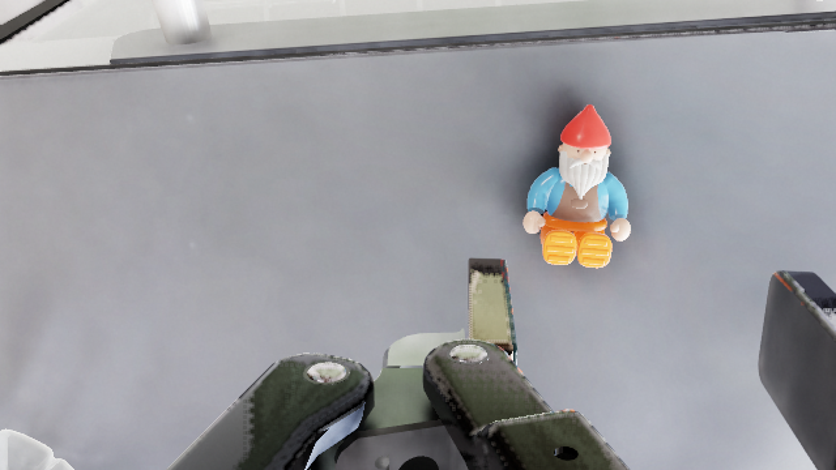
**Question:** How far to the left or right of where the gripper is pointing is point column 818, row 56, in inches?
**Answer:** right: 2.0 inches

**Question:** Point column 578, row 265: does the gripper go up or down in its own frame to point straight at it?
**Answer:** down

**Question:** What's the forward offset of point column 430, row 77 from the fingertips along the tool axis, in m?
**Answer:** 0.059 metres

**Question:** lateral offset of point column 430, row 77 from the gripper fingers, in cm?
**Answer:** left: 3.9 centimetres

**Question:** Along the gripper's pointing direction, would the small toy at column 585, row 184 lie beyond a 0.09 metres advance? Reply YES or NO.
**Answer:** NO

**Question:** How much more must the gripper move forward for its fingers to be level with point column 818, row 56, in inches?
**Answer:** 2.3 inches

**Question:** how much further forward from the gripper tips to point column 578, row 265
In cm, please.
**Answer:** 5.8 centimetres

